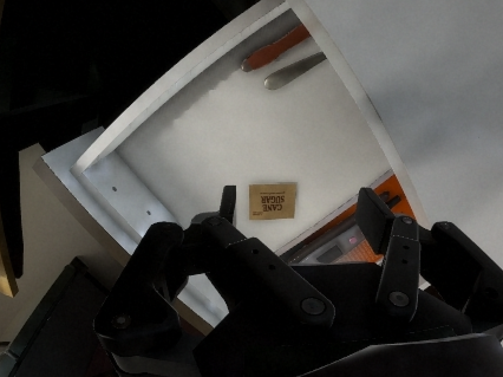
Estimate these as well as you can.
Prompt: Wider than 100mm? I mean the brown sachet.
A. Yes B. No
Response: B

Prompt: Need the closer of the red handled knife at pixel 260,57 and the brown sachet to the camera.
A. the brown sachet B. the red handled knife
Response: B

